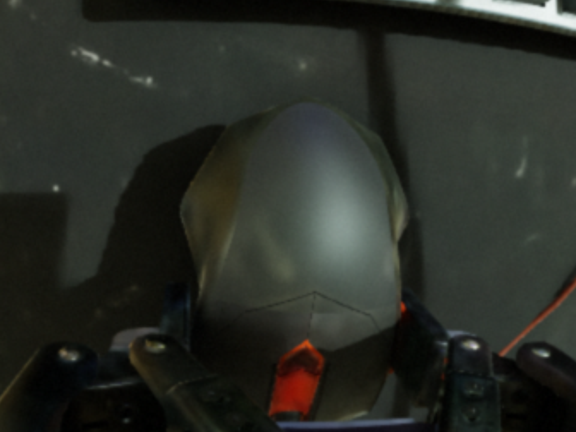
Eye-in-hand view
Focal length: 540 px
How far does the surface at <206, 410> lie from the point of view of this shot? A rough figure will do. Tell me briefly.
Roughly 0.09 meters.
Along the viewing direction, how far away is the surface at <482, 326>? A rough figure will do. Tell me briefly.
0.23 meters or so.
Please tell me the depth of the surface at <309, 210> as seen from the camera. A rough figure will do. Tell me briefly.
Estimated at 0.13 meters.
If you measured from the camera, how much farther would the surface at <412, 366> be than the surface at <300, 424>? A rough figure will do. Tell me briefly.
About 0.05 meters further away.
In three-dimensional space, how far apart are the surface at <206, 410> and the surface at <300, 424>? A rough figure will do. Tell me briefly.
About 0.02 meters, straight-line.
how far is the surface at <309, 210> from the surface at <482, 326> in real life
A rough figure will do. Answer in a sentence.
I'd say 0.14 meters.
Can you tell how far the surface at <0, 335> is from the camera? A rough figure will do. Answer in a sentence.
It's about 0.20 meters away.
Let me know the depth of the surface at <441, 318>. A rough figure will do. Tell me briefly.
0.23 meters from the camera.
